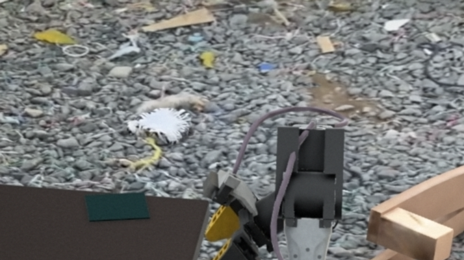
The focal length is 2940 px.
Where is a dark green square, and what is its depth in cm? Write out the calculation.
Location: (101, 212)
Edges: (87, 208), (147, 205)
Span in the image = sqrt((147 - 87)^2 + (208 - 205)^2) = 60 px
Real span: about 8.0 cm
Distance from the camera = focal length * real span / span in the image = 2940 * 8.0 / 60 = 392.0 cm
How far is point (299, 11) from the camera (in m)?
5.212
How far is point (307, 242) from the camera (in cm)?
391.6
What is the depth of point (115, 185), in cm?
463.0
